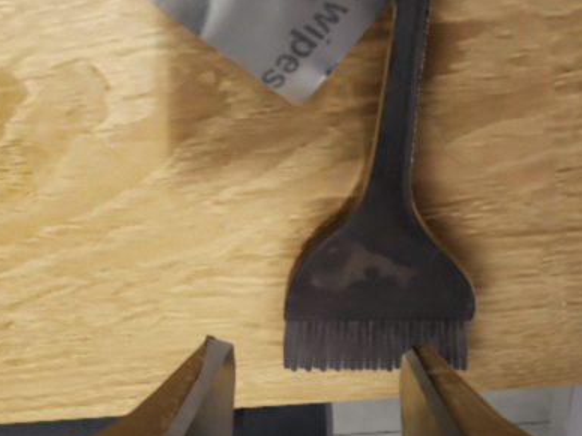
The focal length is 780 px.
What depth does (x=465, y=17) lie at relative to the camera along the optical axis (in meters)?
0.17

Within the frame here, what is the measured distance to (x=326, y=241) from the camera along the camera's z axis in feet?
0.67

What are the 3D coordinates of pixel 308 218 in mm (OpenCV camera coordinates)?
(5, 0, 209)

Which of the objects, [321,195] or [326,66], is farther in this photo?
[321,195]

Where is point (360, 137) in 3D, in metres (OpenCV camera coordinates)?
(0.017, -0.020, 0.191)

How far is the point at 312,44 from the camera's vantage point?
17.2cm

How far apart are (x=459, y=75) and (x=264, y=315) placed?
0.10 m

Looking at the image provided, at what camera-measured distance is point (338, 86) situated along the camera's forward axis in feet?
0.60

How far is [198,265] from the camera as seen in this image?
221 millimetres

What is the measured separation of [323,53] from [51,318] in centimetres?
12.1

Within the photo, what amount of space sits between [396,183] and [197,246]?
0.06 m

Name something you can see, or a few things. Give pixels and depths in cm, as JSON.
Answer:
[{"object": "black long handled brush", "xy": [383, 247], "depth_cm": 20.5}]

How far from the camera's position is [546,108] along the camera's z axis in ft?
0.61

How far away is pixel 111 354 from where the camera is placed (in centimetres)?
24.6

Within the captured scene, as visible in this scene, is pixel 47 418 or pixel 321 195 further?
pixel 47 418

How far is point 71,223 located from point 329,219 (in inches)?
2.73

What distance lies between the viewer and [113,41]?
0.17 m

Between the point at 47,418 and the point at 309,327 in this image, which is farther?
the point at 47,418
